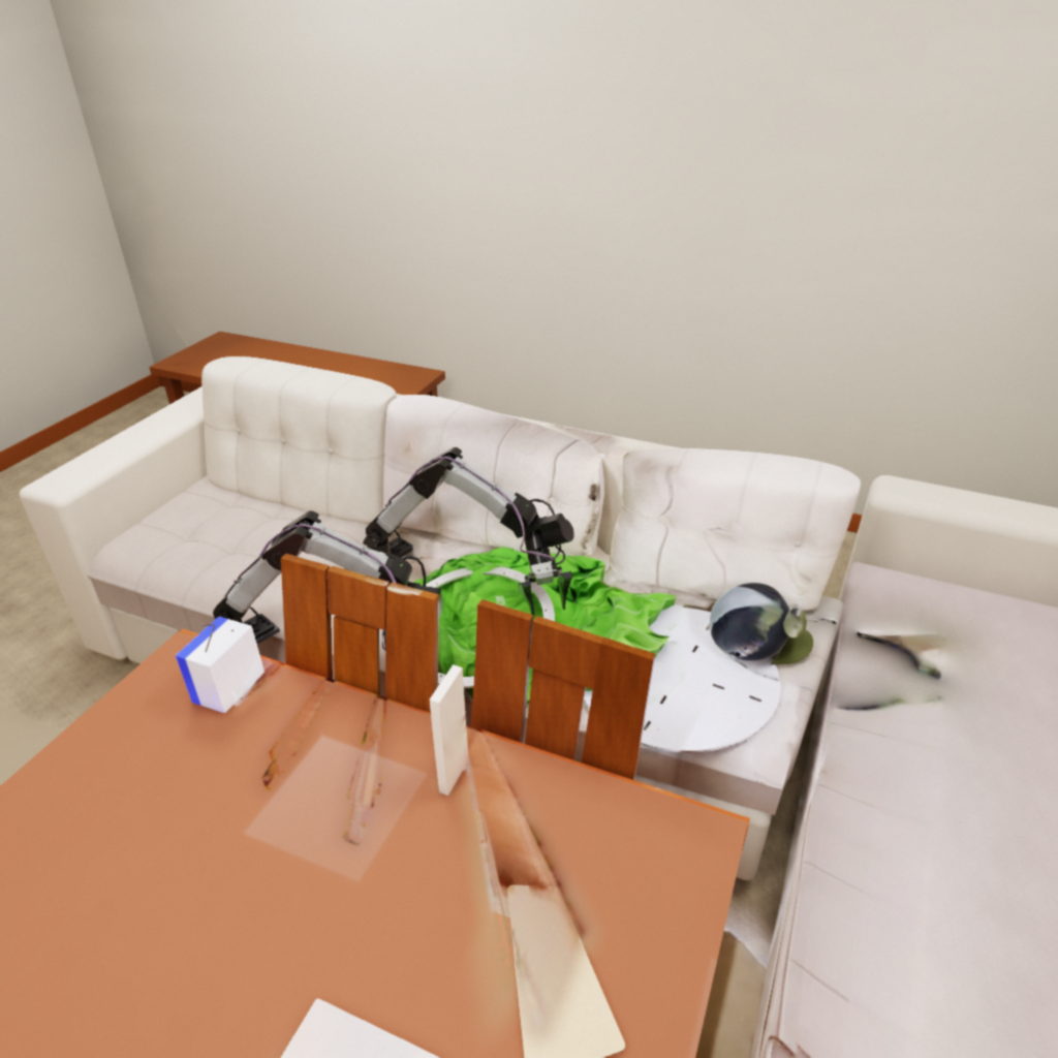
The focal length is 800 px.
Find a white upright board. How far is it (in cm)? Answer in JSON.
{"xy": [449, 767], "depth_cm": 134.6}
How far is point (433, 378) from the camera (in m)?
3.335
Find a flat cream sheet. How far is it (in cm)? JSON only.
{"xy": [573, 1002], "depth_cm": 109.1}
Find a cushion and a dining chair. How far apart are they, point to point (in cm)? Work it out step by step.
Cushion: pixel (781, 545), depth ≈ 197.2 cm
Dining chair: pixel (558, 677), depth ≈ 141.1 cm
Offset across the image ≈ 61.3 cm
Depth offset = 197.2 - 141.1 = 56.1 cm
Total distance = √(offset across the image² + depth offset²) = √(61.3² + 56.1²) = 83.1 cm
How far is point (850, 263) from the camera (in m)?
2.653
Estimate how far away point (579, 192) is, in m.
2.877
